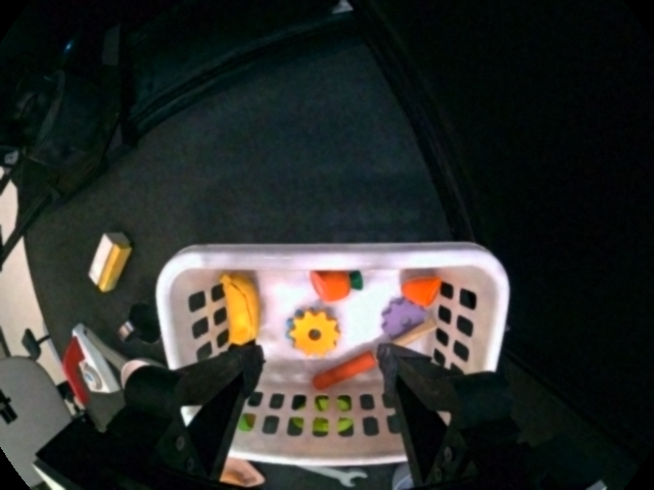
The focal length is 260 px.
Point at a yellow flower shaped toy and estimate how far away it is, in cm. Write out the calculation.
Location: (298, 332)
Edge pixels: (294, 317), (336, 346)
Size in pixels = √((336 - 294)² + (346 - 317)²) = 51 px
True size ≈ 5.3 cm
Depth = focal length · true size / size in pixels = 260 · 5.3 / 51 = 27.0 cm
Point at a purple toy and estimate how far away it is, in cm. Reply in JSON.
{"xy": [412, 311], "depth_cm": 26.8}
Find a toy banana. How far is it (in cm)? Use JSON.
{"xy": [239, 302], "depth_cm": 24.5}
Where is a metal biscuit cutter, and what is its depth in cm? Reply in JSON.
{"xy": [143, 334], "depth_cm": 27.0}
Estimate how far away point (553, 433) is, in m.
0.157
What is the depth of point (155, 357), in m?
0.296
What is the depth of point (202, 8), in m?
0.262
